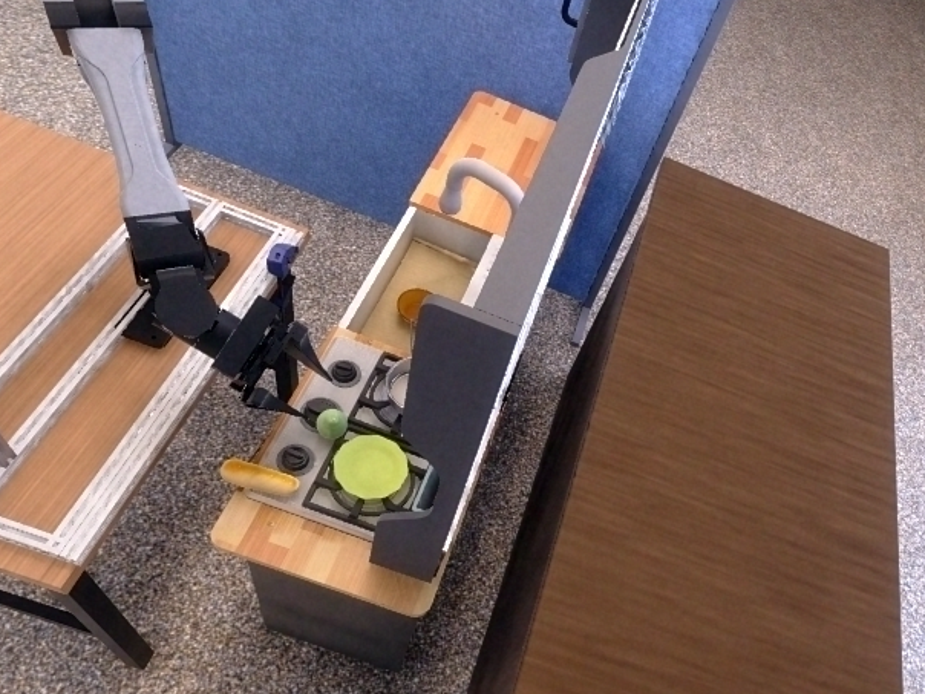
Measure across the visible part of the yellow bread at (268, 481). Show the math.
True span: about 9.9 cm
Opposite edges: (221, 467), (296, 490)
Apparent span = sqrt((296 - 221)^2 + (490 - 467)^2) = 78 px
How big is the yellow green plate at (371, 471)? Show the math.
True span: about 9.5 cm
Opposite edges: (333, 467), (406, 467)
Apparent span = 406 - 333 = 73 px
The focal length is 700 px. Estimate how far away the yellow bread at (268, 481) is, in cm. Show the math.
Distance = focal length * true span / apparent span = 700 * 9.9 / 78 = 88.8 cm
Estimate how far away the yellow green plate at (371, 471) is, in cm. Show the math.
Distance = focal length * true span / apparent span = 700 * 9.5 / 73 = 91.1 cm
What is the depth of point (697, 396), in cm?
100.9
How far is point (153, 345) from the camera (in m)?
0.98
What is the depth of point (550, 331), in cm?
190.1
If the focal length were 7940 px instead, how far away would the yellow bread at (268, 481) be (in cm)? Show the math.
Distance = focal length * true span / apparent span = 7940 * 9.9 / 78 = 1007.8 cm
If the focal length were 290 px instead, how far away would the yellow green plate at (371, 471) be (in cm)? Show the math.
Distance = focal length * true span / apparent span = 290 * 9.5 / 73 = 37.7 cm
